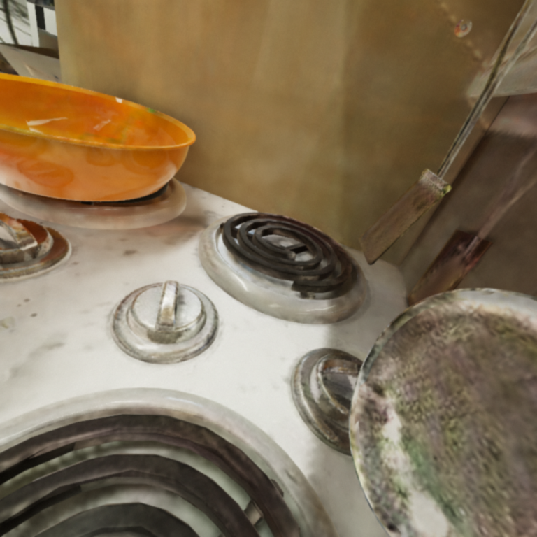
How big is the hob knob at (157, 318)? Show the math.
Actual size ≈ 3.5 cm
Endpoints: (131, 330), (200, 299)
Apparent size = √((200 − 131)² + (330 − 299)²) = 76 px
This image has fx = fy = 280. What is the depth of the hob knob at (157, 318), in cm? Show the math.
Distance from the camera = focal length × actual size ÷ apparent size = 280 × 3.5 ÷ 76 = 12.9 cm
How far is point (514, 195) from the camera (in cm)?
15.8
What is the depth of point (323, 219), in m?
0.28
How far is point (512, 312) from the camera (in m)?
0.05
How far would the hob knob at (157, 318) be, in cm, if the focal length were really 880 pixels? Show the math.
Distance from the camera = focal length × actual size ÷ apparent size = 880 × 3.5 ÷ 76 = 40.5 cm
